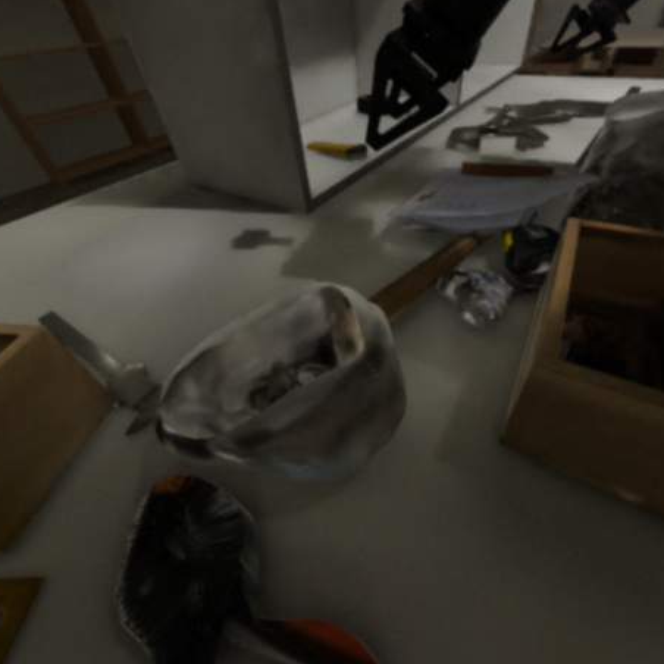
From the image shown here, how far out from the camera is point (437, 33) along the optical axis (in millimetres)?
230

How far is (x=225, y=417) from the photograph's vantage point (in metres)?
0.278

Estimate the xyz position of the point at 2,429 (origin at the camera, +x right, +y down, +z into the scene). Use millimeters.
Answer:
(-198, 58, 228)

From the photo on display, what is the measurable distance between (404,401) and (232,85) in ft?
1.548

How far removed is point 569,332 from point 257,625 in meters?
0.278

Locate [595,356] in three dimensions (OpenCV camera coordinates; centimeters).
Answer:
(19.7, 1.7, 23.6)

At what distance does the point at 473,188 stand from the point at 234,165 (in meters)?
0.377

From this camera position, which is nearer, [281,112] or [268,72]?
[268,72]

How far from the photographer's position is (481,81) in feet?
3.173

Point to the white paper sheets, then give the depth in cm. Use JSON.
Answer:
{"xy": [494, 197], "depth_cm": 40.4}

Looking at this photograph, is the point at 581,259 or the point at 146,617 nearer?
the point at 146,617

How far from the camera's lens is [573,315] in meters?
0.295

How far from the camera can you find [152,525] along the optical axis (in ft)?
0.697

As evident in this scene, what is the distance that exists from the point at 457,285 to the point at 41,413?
13.63 inches

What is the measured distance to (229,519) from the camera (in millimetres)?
204

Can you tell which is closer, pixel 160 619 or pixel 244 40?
pixel 160 619

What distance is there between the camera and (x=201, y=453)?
0.180m

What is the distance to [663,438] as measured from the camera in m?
0.157
